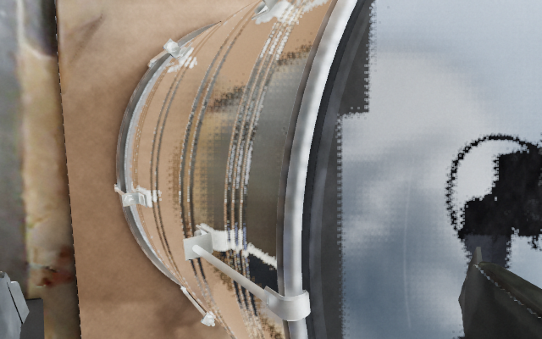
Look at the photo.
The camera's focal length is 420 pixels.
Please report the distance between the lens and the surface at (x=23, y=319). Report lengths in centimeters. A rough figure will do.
about 9 centimeters
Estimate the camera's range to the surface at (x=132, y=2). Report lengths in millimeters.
about 553 millimeters
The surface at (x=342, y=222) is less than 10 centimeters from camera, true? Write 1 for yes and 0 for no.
0
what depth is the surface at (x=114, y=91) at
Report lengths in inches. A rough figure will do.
about 22 inches
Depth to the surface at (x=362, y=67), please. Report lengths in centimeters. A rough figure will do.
about 18 centimeters
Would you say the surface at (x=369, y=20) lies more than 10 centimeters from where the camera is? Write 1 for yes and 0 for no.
1
